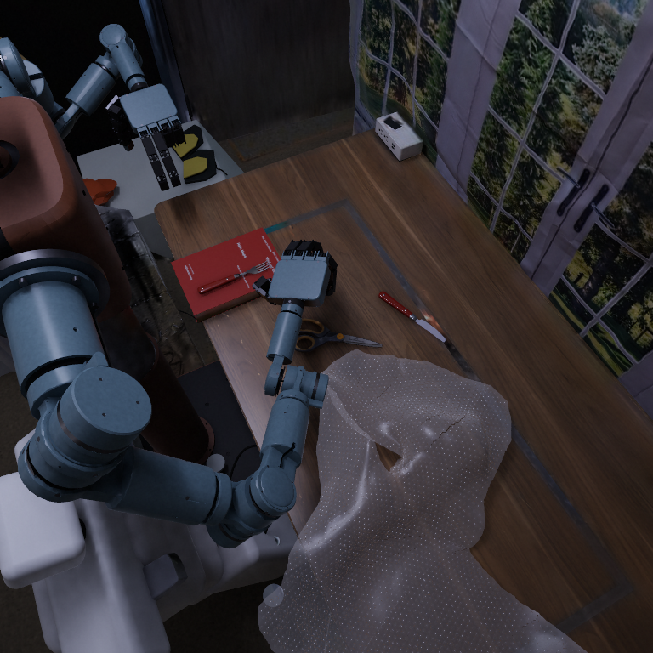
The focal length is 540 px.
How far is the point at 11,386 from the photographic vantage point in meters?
2.124

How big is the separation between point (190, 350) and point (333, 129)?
5.080 ft

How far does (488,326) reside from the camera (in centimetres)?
123.0

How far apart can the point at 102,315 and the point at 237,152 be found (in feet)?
6.773

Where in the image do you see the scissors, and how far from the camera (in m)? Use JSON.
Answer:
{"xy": [326, 336], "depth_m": 1.213}

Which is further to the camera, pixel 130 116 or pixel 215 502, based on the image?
pixel 130 116

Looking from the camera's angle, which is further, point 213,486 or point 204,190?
point 204,190

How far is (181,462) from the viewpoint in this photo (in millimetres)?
740

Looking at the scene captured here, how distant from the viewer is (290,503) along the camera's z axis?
0.784 metres

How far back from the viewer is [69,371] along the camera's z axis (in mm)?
634

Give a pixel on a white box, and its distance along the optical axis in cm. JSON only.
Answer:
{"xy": [397, 143], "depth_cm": 147.3}

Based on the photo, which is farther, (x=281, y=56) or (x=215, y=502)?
(x=281, y=56)

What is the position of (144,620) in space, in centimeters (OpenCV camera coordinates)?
(-31.5, 51.0, 94.5)

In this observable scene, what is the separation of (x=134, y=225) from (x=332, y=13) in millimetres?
1344

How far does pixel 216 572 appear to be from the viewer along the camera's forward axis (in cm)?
136.6

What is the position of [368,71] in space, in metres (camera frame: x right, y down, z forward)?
(0.120, -0.723, 1.546)

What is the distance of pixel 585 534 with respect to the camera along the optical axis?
999mm

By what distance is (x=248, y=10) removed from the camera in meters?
2.335

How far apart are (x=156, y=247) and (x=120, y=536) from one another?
1.549 m

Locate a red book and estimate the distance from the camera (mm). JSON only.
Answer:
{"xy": [253, 254], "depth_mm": 1300}
